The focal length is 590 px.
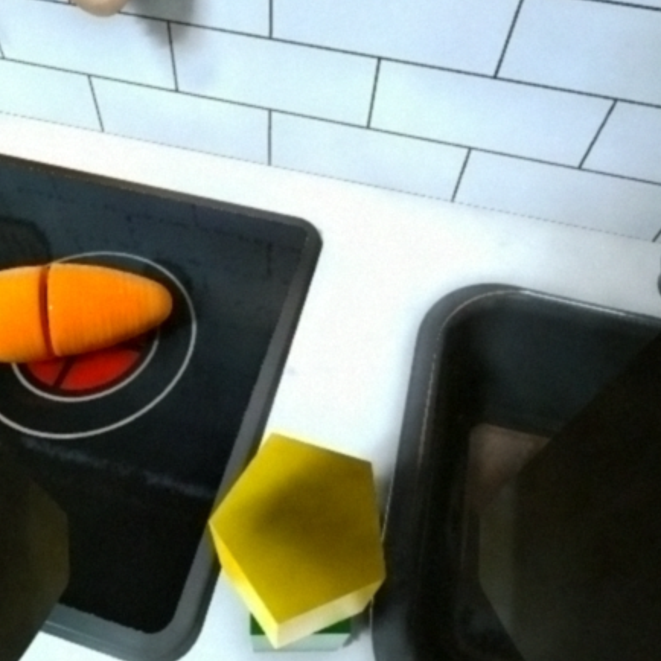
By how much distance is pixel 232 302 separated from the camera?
0.255m

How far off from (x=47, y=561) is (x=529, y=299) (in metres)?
0.228

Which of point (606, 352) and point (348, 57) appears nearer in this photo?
point (348, 57)

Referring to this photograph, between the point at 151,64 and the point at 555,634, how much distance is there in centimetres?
28.3

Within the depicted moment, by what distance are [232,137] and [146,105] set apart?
1.89 inches

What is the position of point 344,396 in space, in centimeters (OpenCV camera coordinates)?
(0.5, 2.6, 24.0)

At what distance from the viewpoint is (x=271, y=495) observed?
13.6 centimetres

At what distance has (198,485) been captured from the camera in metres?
0.211

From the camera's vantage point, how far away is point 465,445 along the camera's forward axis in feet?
0.977

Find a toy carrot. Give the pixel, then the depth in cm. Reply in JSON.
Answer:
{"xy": [93, 296], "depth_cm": 21.3}

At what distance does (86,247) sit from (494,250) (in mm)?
194

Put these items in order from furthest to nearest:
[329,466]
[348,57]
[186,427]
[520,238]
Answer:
[520,238]
[348,57]
[186,427]
[329,466]

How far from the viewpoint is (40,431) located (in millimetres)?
216

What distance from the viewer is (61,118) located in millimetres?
314

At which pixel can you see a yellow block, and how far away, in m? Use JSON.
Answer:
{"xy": [294, 552], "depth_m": 0.130}

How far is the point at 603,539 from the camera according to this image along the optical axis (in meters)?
0.065

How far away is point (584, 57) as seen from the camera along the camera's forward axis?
0.760 ft

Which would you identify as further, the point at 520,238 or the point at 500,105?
the point at 520,238

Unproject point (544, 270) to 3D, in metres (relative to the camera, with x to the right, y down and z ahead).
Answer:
(0.100, -0.029, 0.286)
